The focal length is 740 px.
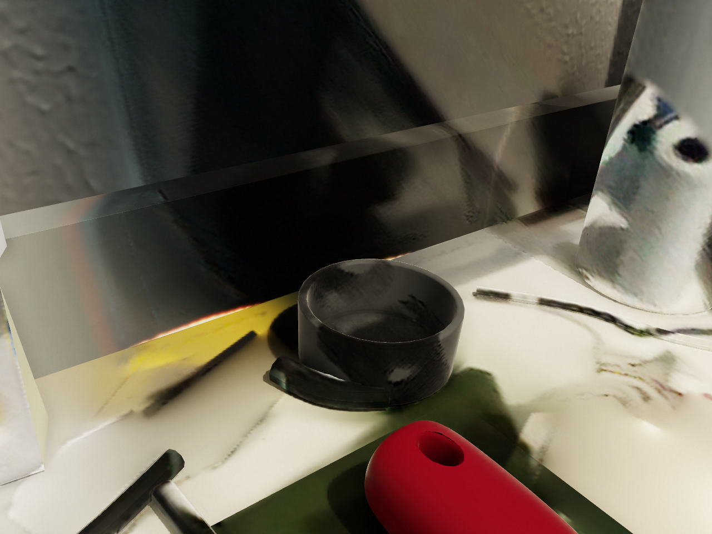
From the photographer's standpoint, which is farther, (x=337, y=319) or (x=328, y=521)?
(x=337, y=319)

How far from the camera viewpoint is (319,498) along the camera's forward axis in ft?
0.653

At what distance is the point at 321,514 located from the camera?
0.636 feet

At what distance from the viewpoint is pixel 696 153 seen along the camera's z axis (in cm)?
26.7

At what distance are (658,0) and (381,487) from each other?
0.198 meters

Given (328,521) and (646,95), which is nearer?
(328,521)

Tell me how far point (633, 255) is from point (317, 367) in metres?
0.138

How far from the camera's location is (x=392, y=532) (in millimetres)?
177

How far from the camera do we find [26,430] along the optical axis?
0.198 m

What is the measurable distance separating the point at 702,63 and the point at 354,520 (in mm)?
191

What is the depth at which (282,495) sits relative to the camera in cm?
19.9

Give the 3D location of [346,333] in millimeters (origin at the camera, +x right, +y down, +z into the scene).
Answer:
(-3, 24, 266)

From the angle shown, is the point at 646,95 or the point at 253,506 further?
the point at 646,95

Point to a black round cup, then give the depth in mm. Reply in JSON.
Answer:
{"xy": [360, 340], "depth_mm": 226}

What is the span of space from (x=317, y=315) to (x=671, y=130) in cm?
14.4

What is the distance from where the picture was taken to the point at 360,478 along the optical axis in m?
0.206

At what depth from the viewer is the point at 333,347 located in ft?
0.754

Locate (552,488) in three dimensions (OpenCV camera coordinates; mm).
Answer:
(55, 62, 208)
